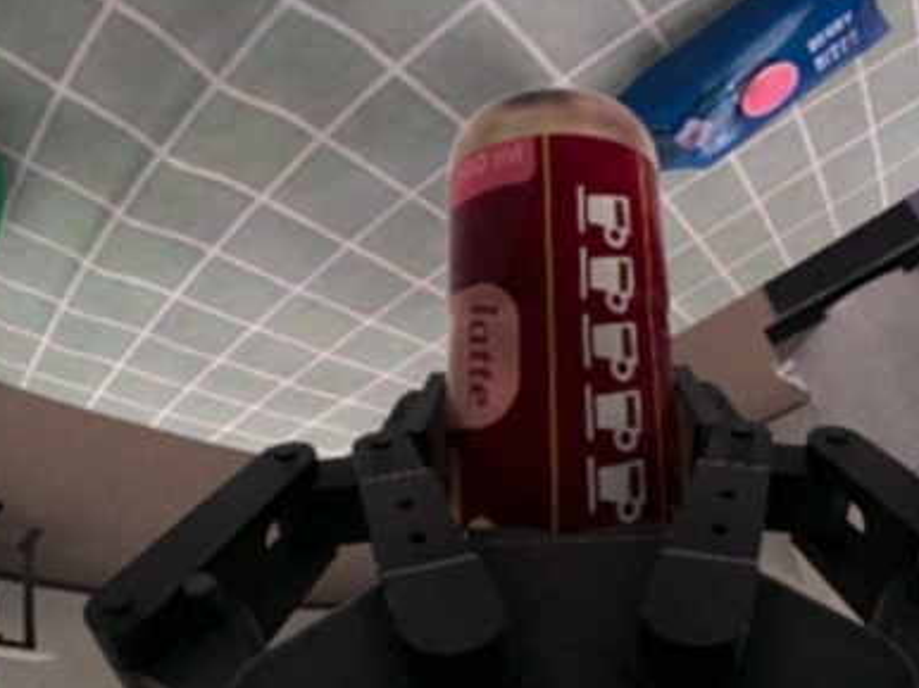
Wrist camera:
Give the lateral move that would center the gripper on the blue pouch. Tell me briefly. Roughly 0.074m right for the blue pouch.
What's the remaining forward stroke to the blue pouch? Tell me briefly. Close to 0.050m.
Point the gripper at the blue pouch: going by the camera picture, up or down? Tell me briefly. Looks like up.
